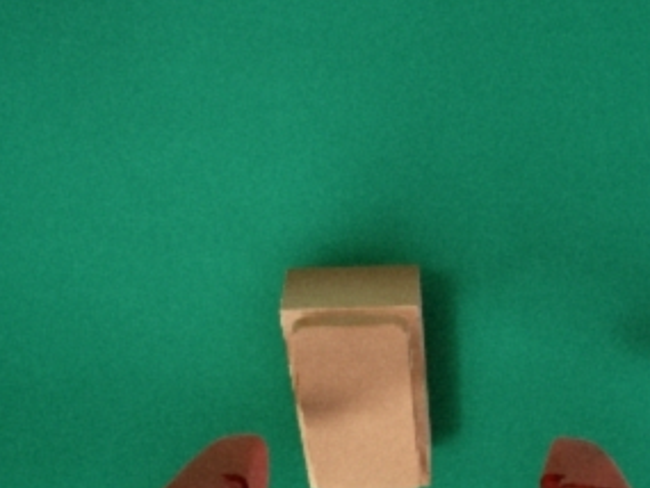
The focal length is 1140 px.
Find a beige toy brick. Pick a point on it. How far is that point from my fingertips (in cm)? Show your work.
Where the fingertips would meet: pixel (405, 454), depth ≈ 13.3 cm
Beige toy brick: pixel (366, 441), depth ≈ 14.2 cm
Ahead = object depth − fingertip depth = 14.2 − 13.3 = 0.9 cm
Right of the fingertips ≈ -0.5 cm
Down from the fingertips ≈ 0.0 cm
Straight-line distance = √(ahead² + right² + down²) = √(0.9² + (-0.5)² + 0.0²) = 1.0 cm
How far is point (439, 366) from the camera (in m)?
0.15
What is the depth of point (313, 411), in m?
0.14
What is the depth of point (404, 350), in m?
0.13
